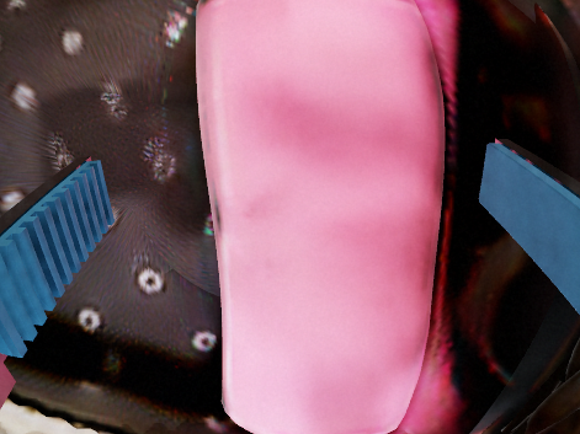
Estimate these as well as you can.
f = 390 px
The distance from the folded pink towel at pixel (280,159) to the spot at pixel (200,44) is 47 millimetres.
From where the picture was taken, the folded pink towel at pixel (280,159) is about 100 millimetres away.
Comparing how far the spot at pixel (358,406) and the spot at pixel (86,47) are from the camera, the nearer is the spot at pixel (358,406).
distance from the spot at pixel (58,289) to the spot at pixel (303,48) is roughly 81 millimetres
